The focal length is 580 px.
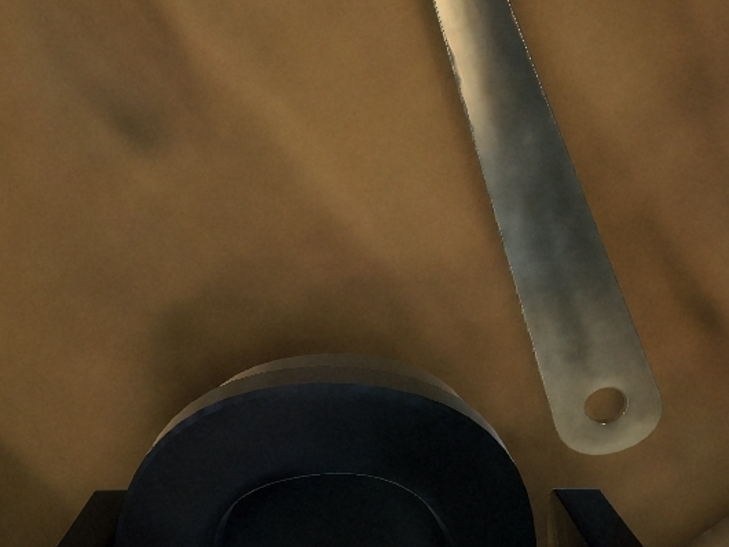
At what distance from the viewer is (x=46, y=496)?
11.1 centimetres

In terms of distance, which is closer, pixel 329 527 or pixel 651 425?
pixel 329 527

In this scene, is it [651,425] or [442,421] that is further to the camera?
[651,425]

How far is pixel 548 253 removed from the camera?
9.8 centimetres

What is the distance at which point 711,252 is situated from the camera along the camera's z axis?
10.2 centimetres

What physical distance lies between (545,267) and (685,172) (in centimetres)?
2.9

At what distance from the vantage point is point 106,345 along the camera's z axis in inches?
4.07

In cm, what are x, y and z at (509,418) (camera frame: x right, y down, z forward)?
(2.7, 2.7, 11.0)

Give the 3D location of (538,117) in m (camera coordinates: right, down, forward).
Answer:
(0.027, -0.025, 0.091)

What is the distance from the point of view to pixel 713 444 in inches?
4.44

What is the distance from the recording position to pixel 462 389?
0.354 ft

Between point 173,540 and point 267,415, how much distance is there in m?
0.02

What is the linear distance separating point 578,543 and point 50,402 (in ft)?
0.30

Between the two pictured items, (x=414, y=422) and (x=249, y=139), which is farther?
(x=249, y=139)

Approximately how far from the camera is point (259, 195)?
0.318ft

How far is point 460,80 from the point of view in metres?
0.09

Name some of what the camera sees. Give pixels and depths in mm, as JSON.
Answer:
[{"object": "small strainer", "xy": [597, 325], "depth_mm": 103}]

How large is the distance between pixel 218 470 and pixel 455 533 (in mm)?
31
